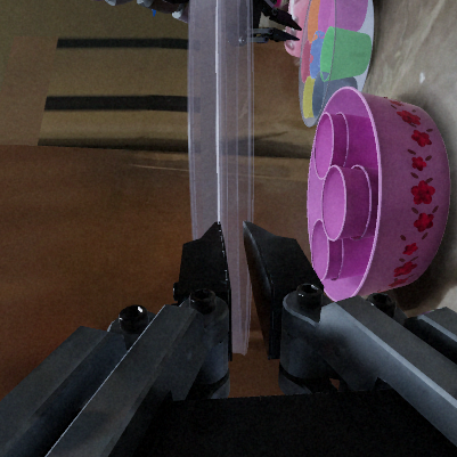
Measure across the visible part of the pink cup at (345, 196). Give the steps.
Physical span ≈ 7.0 cm
Edge pixels: (345, 167), (345, 237)
Apparent span = 237 - 167 = 70 px
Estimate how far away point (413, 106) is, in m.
0.354
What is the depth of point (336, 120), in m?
0.387
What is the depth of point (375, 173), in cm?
33.6
